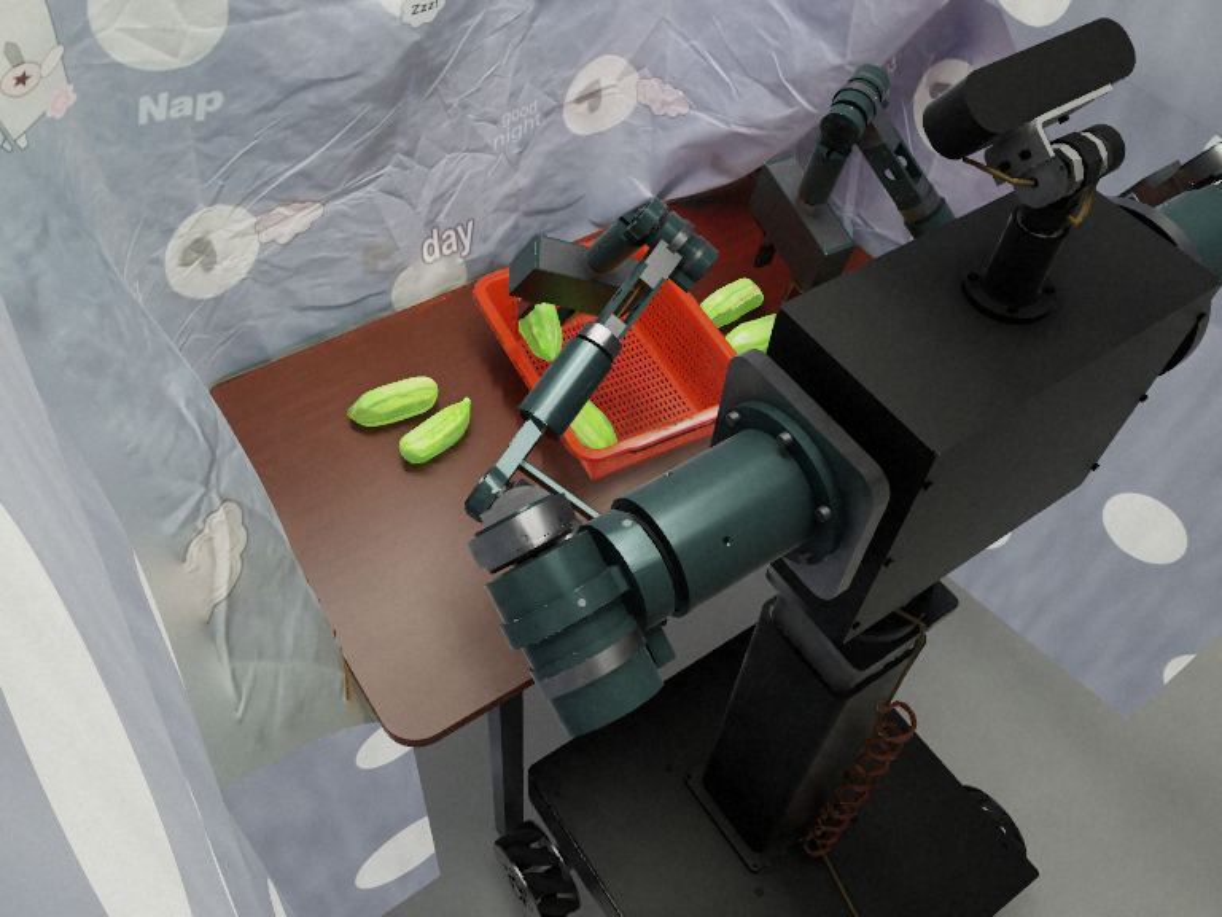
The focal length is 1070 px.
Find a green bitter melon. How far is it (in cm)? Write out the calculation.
Pixel: (393, 406)
Edges: (350, 417), (437, 387)
Apparent size = √((437 − 350)² + (417 − 387)²) = 92 px
Physical size ≈ 11.9 cm
Distance = focal length × physical size / apparent size = 1070 × 11.9 / 92 = 138.4 cm
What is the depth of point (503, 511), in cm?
77.2
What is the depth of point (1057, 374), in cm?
74.2
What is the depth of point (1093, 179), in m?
0.69
